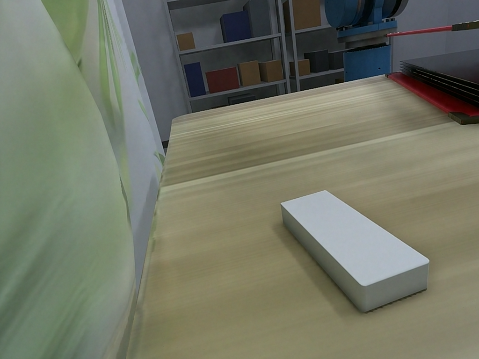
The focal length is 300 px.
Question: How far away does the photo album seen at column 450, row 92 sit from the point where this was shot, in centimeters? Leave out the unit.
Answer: 27.6

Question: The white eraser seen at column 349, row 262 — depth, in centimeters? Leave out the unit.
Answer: 8.4

